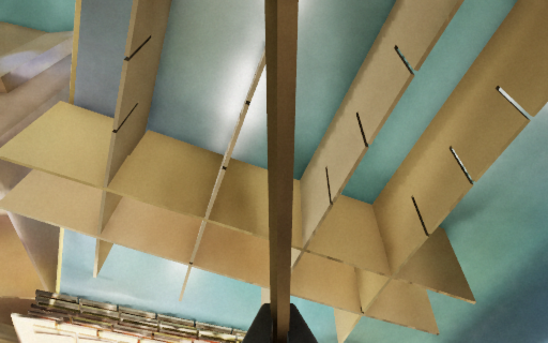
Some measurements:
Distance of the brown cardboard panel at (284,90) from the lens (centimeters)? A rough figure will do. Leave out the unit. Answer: 6
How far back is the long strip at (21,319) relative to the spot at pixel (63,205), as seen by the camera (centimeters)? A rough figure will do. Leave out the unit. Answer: 17
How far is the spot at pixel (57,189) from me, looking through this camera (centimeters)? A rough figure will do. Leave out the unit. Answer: 36
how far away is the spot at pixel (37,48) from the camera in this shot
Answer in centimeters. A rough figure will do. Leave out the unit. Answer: 103
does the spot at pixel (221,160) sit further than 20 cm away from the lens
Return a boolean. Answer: true
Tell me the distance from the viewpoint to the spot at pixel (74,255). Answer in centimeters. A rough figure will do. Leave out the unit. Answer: 50
